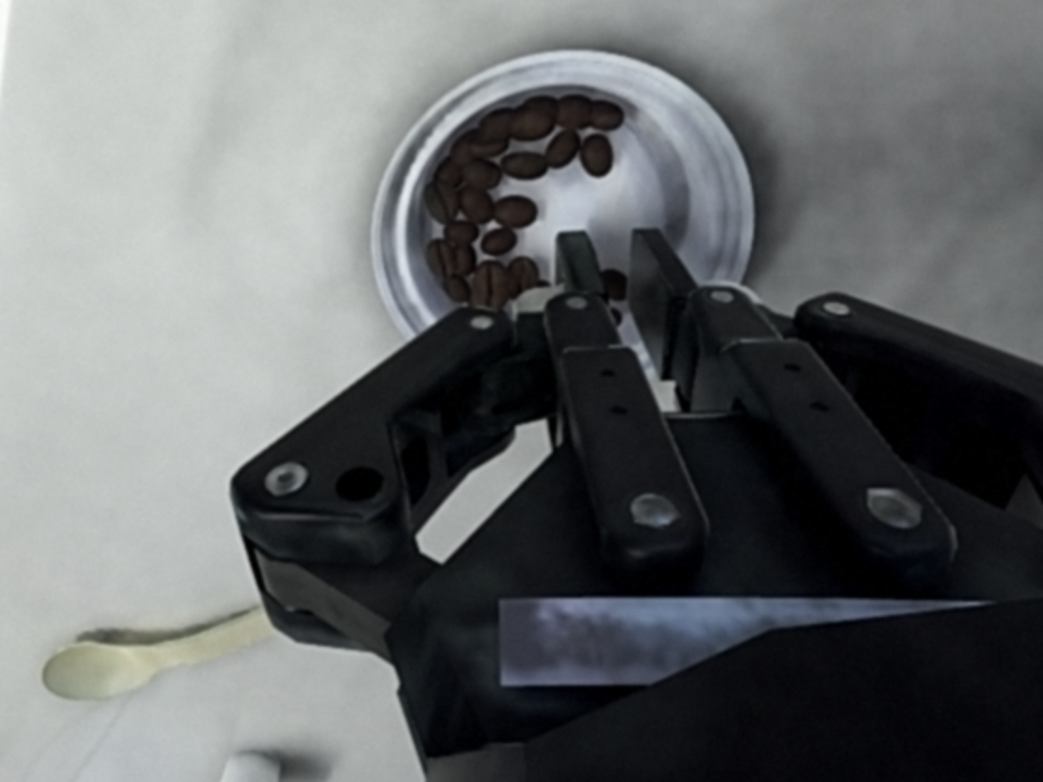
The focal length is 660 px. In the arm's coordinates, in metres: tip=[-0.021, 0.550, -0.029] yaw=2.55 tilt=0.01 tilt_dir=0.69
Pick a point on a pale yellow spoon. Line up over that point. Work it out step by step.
Pale yellow spoon: at (97, 664)
Spot straight below the gripper: (599, 243)
Gap right in the image ≈ -0.206 m
Gap up in the image ≈ -0.188 m
Image right, in the arm's axes = (cos(yaw), sin(yaw)) = (cos(2.55), sin(2.55)) = (-0.830, 0.558)
Image up, in the arm's axes = (-sin(yaw), cos(yaw)) = (-0.558, -0.830)
Move = gap right × image right + gap up × image up = -0.206 × (-0.830, 0.558) + (-0.188) × (-0.558, -0.830) = (0.276, 0.041) m
New position = tip + move = (-0.021, 0.550) + (0.276, 0.041) = (0.255, 0.591) m
Length of the move = √(0.276² + 0.041²) = 0.279 m
Lined up before the move (within 0.02 m)? 0.279 ≥ 0.02, so no
